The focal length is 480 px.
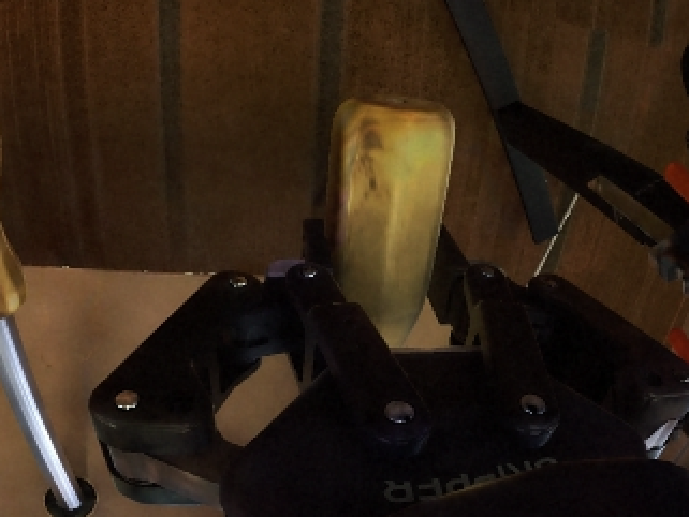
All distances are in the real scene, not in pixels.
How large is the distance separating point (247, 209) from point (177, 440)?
0.952m

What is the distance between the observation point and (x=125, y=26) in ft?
2.580

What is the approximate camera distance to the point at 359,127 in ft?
0.410

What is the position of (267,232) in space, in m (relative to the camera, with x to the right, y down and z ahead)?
(-0.167, -0.056, 1.034)

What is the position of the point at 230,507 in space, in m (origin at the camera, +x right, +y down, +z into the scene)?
(-0.017, 0.040, 0.068)

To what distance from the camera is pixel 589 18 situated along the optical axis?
87.1 cm

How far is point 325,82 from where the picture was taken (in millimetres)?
893

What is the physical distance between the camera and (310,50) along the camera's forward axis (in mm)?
859

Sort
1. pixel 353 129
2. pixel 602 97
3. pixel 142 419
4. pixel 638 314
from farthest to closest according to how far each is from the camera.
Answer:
pixel 638 314
pixel 602 97
pixel 353 129
pixel 142 419

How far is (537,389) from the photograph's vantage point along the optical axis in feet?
0.277

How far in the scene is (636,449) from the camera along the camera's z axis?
78 millimetres

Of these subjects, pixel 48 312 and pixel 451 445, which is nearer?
pixel 451 445

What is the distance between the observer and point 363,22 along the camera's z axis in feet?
2.767

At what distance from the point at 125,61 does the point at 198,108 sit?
0.589 feet

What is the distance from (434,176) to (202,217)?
3.054ft

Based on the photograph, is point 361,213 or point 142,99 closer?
point 361,213

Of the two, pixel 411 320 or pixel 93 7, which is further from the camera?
pixel 93 7

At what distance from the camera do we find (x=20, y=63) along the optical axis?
30.72 inches

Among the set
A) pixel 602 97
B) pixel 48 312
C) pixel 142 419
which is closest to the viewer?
pixel 142 419

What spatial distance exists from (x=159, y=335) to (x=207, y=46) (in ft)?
2.869

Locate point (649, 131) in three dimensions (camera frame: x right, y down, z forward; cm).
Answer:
(77.0, -30.0, 101.3)

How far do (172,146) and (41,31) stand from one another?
381 mm

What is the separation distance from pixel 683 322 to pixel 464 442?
1.714 metres
